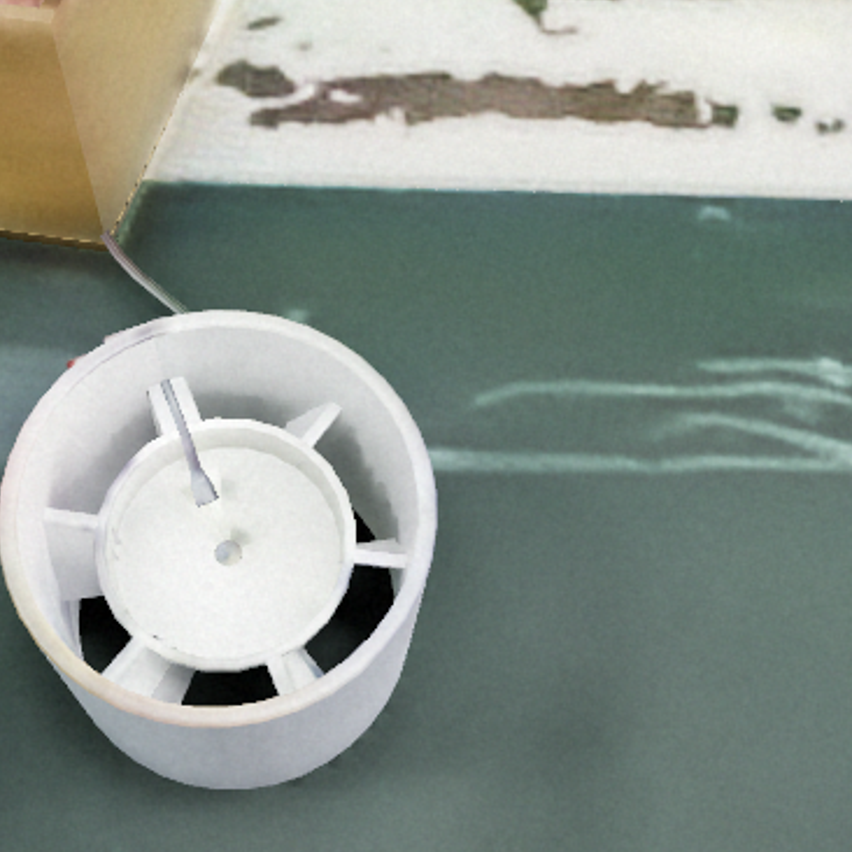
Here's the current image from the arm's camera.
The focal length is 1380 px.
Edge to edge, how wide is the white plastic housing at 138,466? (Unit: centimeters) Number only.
5.6

